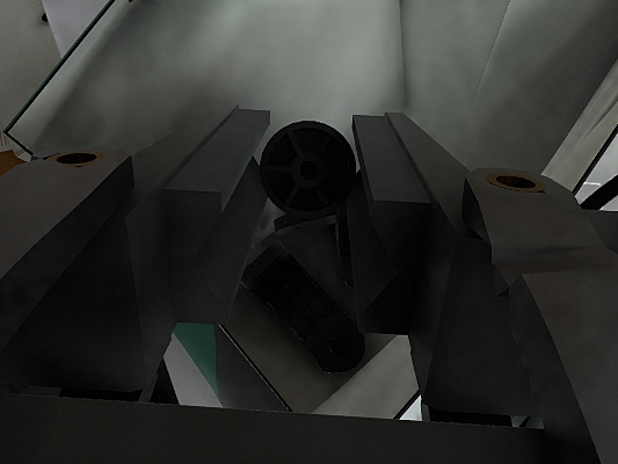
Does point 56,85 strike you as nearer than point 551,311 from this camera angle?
No

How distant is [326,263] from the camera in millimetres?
320

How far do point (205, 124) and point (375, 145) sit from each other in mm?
33

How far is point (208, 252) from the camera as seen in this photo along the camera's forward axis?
2.74 inches

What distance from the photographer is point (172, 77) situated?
0.626ft

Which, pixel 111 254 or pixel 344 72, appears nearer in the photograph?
pixel 111 254

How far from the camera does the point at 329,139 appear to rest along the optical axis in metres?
0.109

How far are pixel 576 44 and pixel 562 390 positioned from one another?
0.215 m

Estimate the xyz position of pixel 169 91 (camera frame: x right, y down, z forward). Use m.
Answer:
(-0.059, -0.059, 0.194)

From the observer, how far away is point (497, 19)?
0.653 ft

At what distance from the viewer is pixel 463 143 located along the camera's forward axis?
274mm

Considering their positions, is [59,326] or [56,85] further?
[56,85]

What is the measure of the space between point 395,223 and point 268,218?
9.92 inches

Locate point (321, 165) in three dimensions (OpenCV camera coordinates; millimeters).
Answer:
(3, -16, 109)

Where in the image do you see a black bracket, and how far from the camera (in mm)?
(331, 321), 297 mm

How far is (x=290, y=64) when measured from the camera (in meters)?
0.234

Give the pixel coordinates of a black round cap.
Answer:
(314, 151)

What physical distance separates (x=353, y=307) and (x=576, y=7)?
208mm

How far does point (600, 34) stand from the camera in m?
0.186
